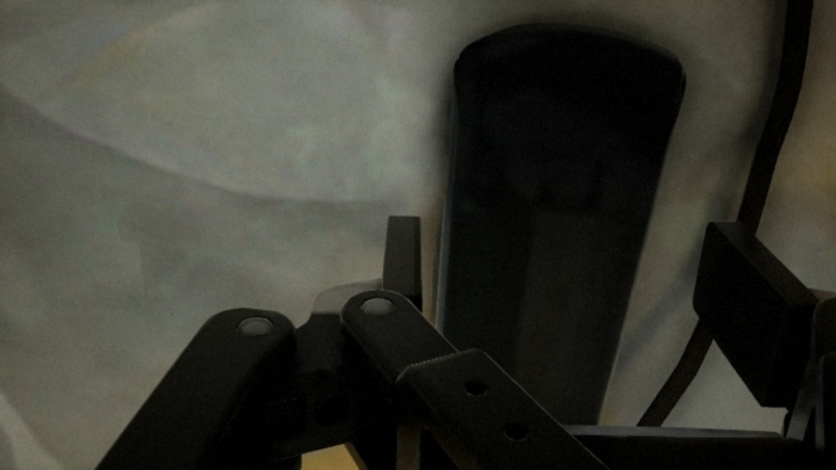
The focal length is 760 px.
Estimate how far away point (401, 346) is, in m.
0.107
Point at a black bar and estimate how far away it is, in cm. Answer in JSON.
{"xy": [553, 295], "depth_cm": 18.1}
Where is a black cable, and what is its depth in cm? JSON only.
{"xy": [758, 186], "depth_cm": 17.8}
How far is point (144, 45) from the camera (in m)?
0.140
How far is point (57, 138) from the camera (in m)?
0.147
